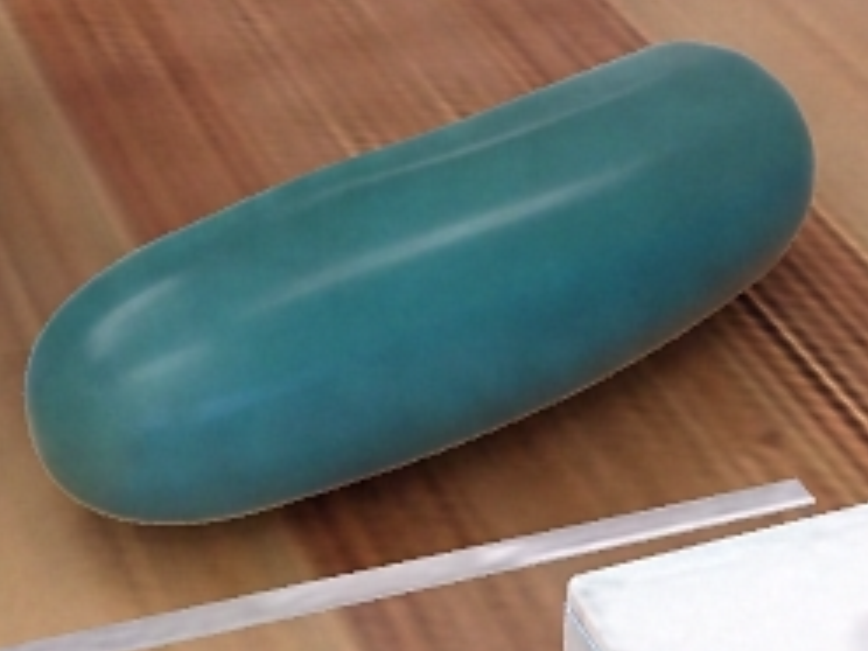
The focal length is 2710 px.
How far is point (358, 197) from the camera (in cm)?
20.0
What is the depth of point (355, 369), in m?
0.194
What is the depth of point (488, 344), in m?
0.200
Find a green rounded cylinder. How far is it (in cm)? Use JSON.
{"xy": [628, 159], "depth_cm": 21.0}
